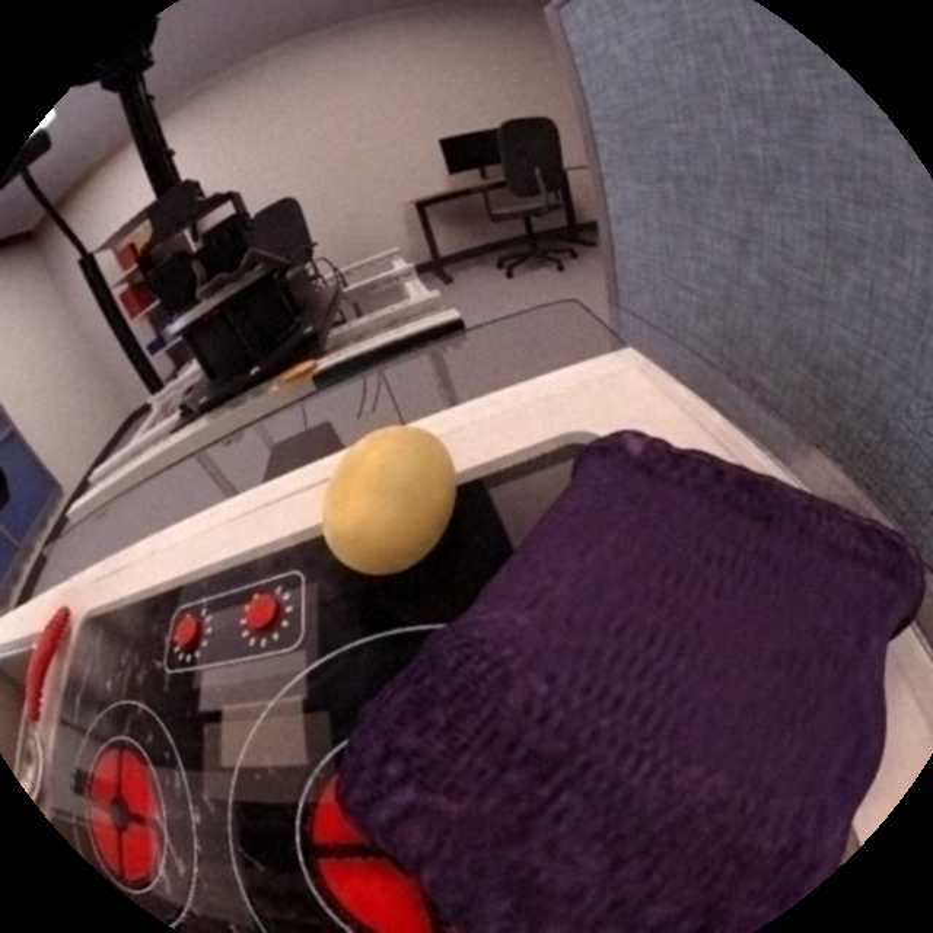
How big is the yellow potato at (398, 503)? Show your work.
Real span ≈ 3.3 cm
Endpoints: (333, 471), (445, 527)
Span in the image = sqrt((445 - 333)^2 + (527 - 471)^2) = 125 px
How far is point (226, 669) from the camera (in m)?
0.088
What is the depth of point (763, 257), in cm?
12.6
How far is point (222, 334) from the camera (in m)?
0.236
